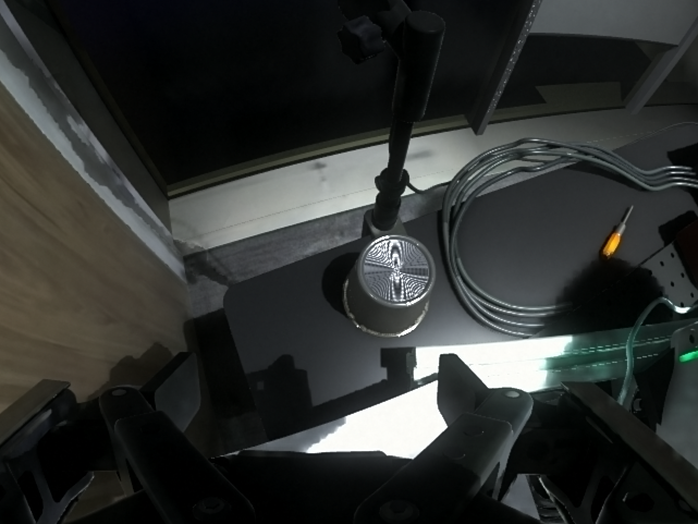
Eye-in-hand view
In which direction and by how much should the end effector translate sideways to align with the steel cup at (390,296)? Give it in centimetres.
4.5 cm to the right
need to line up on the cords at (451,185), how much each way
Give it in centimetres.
11.8 cm to the right / 9.1 cm up
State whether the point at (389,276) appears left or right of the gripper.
right
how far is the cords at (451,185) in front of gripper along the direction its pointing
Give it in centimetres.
around 21.3 cm
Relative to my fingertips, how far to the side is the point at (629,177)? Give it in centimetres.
34.4 cm to the right
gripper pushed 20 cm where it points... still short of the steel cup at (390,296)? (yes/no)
no
